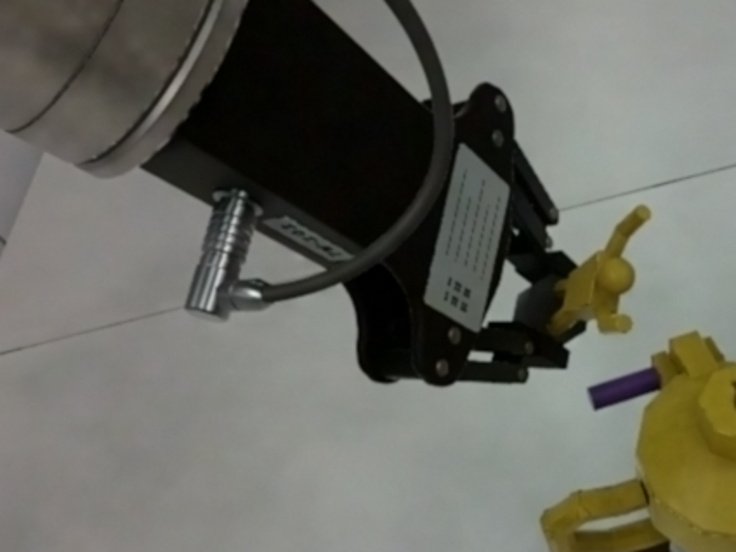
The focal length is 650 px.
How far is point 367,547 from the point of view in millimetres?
433

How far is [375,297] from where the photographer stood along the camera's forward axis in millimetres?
188

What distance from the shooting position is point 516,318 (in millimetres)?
228

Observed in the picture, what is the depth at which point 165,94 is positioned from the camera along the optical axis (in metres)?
0.123

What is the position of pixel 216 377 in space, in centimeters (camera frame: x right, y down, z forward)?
(-12.1, 10.0, 61.0)

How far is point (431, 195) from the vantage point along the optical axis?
0.436ft

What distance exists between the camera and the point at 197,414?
585mm

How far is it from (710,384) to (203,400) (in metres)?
0.478

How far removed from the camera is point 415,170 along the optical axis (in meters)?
0.171

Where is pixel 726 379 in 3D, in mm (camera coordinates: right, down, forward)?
(120, 34, 191)

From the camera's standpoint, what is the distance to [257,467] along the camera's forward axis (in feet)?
1.704
